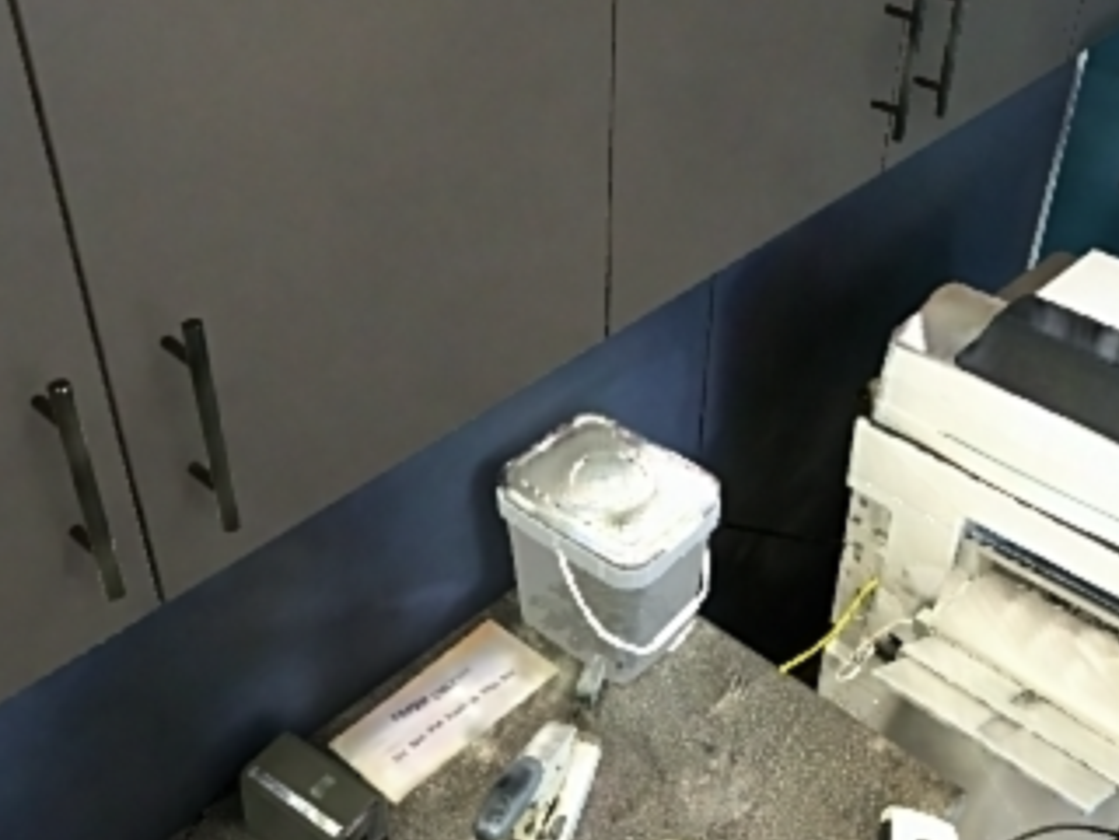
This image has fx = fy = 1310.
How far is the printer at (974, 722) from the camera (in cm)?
146.2
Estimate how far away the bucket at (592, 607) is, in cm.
168.6
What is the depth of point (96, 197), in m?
0.700
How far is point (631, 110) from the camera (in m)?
1.020
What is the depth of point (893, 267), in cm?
230.2
